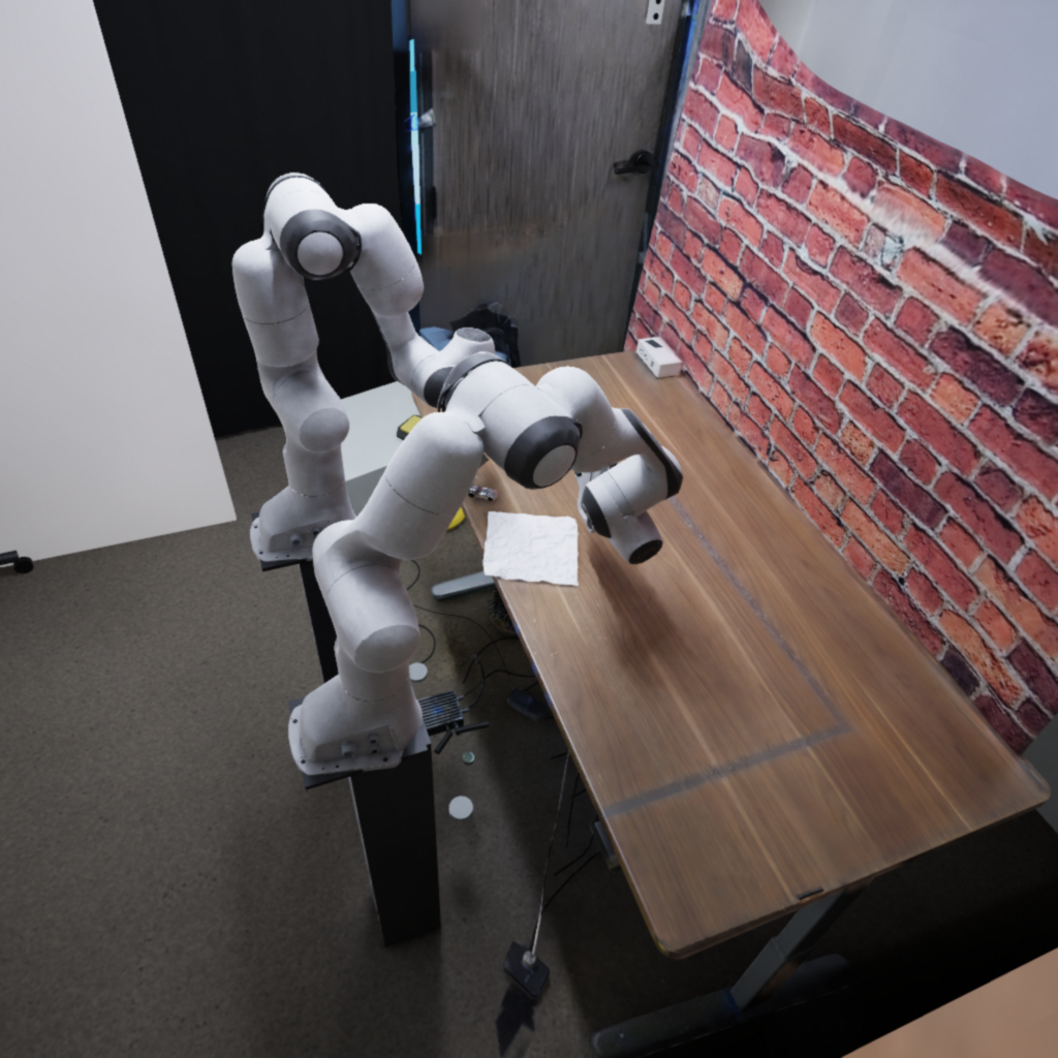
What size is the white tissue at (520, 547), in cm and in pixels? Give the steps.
Actual size ≈ 19.7 cm
Opposite edges: (484, 545), (577, 551)
Size in the image = √((577 - 484)² + (551 - 545)²) = 93 px
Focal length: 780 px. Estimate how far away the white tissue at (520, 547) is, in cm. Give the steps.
Depth = focal length · actual size / size in the image = 780 · 19.7 / 93 = 165.2 cm
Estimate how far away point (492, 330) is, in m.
3.176
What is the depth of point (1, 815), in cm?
206.9
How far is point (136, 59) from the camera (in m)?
2.236
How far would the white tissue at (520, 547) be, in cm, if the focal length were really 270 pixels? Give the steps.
Depth = focal length · actual size / size in the image = 270 · 19.7 / 93 = 57.2 cm
